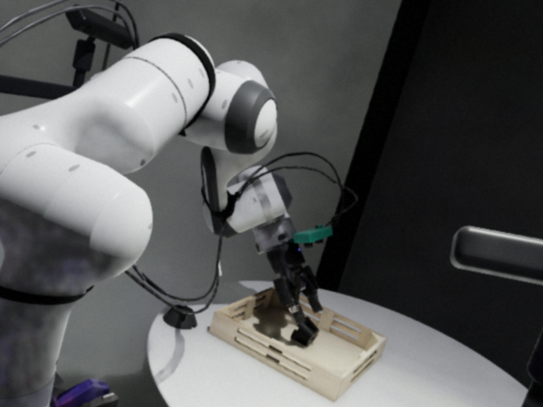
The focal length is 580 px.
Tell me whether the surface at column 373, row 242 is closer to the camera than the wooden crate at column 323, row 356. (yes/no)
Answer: no
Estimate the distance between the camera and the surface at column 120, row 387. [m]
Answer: about 1.83m
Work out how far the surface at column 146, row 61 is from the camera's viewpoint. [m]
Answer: about 0.66m
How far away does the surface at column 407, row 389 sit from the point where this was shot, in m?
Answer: about 1.22m
